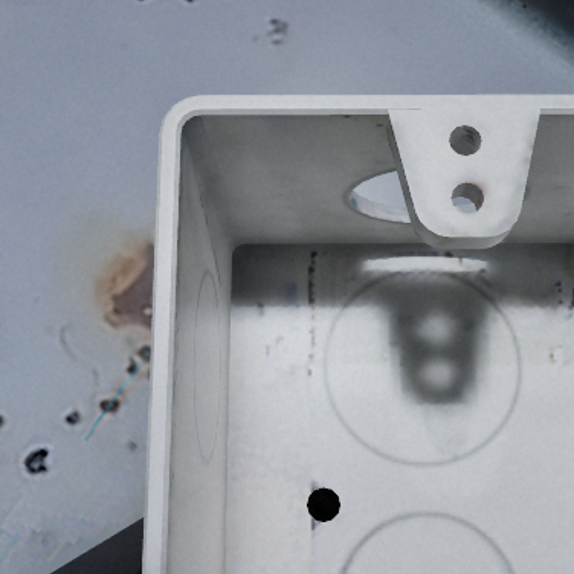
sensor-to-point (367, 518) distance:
13 cm
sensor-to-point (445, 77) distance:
17 cm
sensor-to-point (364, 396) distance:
13 cm
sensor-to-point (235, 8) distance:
17 cm
